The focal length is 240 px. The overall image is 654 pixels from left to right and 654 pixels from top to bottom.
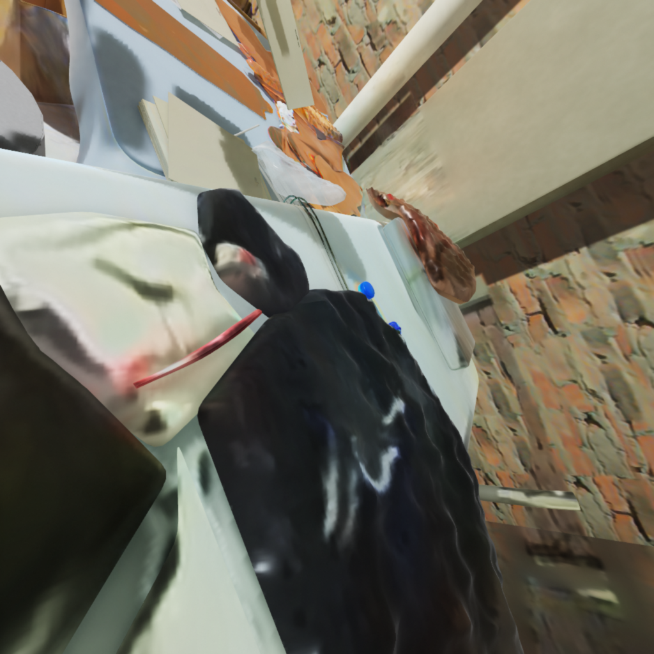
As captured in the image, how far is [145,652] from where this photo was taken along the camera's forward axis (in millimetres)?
110

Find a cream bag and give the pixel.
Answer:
(115,313)

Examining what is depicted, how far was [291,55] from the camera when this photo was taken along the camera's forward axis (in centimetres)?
43.4

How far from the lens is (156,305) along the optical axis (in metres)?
0.154

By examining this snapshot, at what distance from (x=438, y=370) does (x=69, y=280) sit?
54.4cm

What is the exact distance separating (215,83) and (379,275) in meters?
0.595

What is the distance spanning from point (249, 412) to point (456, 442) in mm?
333

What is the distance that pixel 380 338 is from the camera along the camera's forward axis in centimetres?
30.3

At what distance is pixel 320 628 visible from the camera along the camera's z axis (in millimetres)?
140

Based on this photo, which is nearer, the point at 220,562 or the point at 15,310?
the point at 15,310

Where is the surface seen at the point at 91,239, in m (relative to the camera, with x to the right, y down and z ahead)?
(-0.142, -0.053, 0.144)

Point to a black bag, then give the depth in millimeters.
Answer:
(372, 444), 227 millimeters

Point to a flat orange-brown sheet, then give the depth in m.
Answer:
(174, 39), 0.505 m

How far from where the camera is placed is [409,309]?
50.9cm

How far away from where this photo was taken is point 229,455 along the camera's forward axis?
0.467ft

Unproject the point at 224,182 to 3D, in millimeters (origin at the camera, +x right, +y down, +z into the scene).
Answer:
(-183, -257, 427)

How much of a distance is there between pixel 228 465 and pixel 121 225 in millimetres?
168

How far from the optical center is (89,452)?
0.110 m

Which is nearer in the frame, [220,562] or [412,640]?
[220,562]

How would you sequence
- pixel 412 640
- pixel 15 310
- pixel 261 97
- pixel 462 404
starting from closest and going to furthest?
1. pixel 15 310
2. pixel 412 640
3. pixel 462 404
4. pixel 261 97
